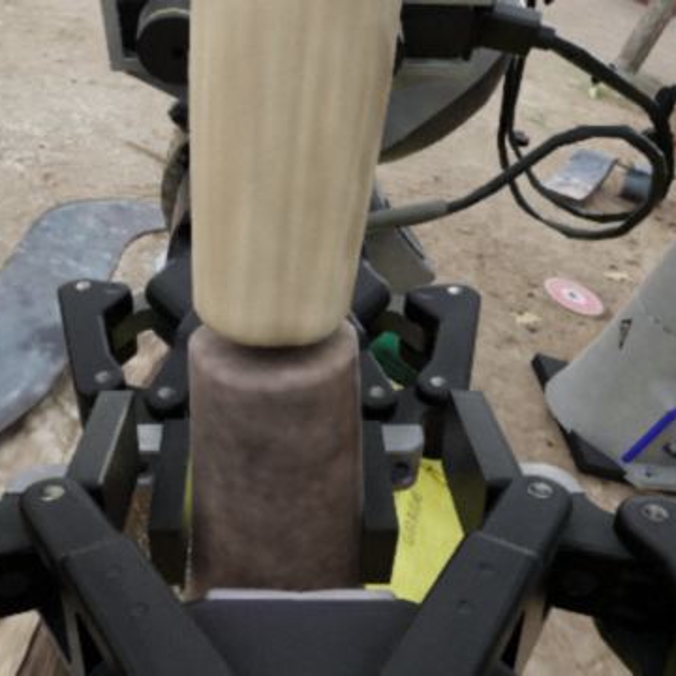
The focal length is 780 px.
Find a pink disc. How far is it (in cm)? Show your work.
Location: (553, 286)
Edge pixels: (544, 279), (602, 314)
Size in the image = √((602 - 544)² + (314 - 279)²) = 68 px
Physical size ≈ 8.8 cm
Depth = focal length · physical size / size in the image = 780 · 8.8 / 68 = 100.9 cm
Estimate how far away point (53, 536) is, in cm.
12.9
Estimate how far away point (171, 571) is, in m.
0.188
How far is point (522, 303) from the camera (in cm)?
100.7
